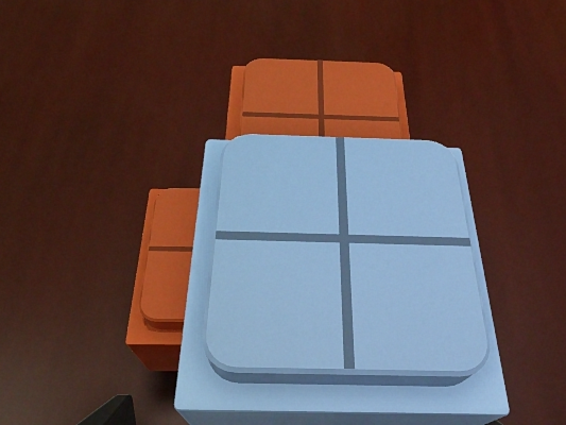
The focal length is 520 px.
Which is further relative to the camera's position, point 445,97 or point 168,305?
point 445,97

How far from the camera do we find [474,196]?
0.152m

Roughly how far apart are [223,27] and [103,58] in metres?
0.043

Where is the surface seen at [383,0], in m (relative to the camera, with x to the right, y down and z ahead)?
(0.038, -0.080, 0.195)

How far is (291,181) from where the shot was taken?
0.055 m

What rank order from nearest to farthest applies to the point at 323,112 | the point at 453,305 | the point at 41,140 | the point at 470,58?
the point at 453,305
the point at 323,112
the point at 41,140
the point at 470,58

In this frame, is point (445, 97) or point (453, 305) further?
point (445, 97)

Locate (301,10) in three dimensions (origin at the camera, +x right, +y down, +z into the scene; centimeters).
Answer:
(0.7, -7.4, 19.1)

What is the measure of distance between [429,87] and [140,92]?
0.095 m

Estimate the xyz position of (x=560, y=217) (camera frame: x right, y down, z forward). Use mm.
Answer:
(81, 1, 149)

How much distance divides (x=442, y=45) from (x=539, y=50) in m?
0.035

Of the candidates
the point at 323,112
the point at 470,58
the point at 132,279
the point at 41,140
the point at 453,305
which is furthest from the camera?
the point at 470,58

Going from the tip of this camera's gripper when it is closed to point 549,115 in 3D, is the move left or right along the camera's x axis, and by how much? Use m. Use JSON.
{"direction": "right", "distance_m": 0.087}

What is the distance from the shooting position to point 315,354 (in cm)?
4.6

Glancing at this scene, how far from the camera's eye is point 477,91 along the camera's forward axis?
17.3cm

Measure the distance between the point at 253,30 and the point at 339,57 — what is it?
3.3 centimetres

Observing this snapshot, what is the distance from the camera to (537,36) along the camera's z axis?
18.7 centimetres

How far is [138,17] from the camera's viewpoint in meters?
0.187

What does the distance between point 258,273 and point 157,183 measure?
4.27 inches

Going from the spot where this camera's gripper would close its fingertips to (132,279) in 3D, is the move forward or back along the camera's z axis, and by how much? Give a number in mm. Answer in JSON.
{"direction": "forward", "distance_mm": 34}

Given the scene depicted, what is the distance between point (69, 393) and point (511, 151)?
141 mm

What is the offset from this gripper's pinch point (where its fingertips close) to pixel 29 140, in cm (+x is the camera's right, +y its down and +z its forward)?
(-7.7, -6.2, 5.6)

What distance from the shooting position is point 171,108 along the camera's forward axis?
0.166 meters

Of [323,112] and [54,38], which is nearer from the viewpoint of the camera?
[323,112]

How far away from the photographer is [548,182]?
6.10 inches

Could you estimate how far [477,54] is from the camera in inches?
7.16

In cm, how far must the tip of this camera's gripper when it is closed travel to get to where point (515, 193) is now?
9.6
